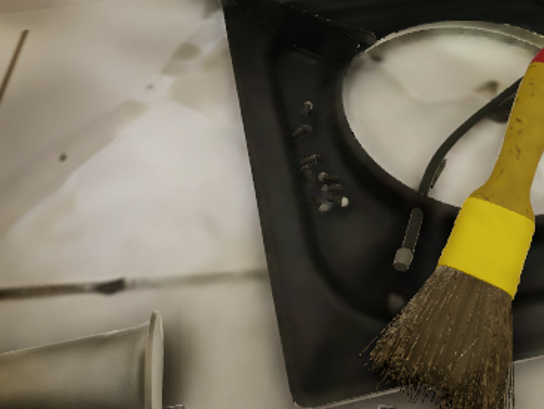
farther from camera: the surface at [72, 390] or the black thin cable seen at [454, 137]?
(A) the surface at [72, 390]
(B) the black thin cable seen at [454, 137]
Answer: B
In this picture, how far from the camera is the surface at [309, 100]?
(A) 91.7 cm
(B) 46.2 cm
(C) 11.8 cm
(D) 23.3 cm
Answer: D
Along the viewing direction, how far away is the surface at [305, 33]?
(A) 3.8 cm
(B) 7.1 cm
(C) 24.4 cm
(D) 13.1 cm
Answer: C
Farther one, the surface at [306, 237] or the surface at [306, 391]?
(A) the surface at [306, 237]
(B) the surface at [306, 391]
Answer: A
